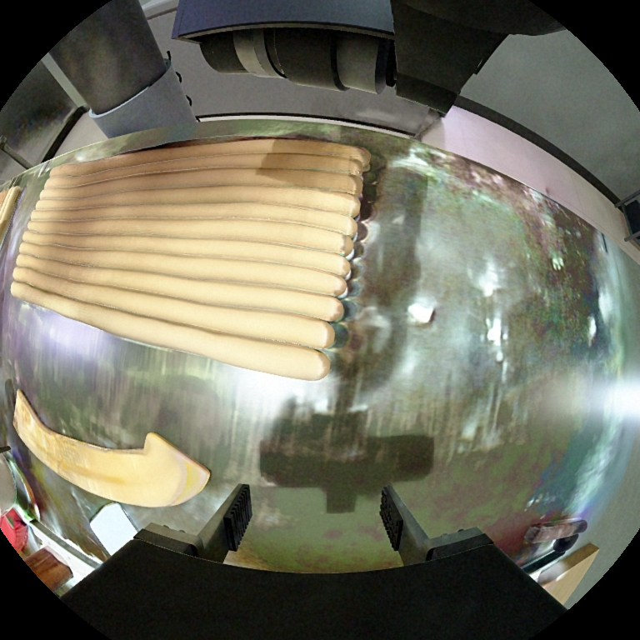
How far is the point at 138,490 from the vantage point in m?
0.198

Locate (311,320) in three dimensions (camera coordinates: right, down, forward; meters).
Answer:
(-0.007, 0.000, 0.211)

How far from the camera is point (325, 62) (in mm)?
88

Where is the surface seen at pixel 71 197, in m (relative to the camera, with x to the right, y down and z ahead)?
(-0.369, -0.183, 0.234)

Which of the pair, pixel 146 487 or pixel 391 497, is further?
pixel 146 487

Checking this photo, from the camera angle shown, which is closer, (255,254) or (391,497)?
(391,497)

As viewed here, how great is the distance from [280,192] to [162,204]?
0.435ft

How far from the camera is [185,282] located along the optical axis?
0.218 metres

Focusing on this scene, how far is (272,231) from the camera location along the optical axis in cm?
22.4

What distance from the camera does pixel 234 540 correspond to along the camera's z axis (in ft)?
0.308

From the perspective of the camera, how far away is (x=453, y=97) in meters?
0.087

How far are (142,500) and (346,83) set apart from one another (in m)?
0.408

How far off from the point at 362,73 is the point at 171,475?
1.154 feet

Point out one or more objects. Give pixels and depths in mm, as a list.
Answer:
- dough roll [202,313]: 214 mm
- yellow dough strip [82,463]: 197 mm

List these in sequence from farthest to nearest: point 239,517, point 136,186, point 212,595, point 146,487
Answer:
1. point 136,186
2. point 146,487
3. point 239,517
4. point 212,595

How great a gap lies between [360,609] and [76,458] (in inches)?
14.61

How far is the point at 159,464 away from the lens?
0.673ft

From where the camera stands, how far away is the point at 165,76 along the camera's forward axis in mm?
250
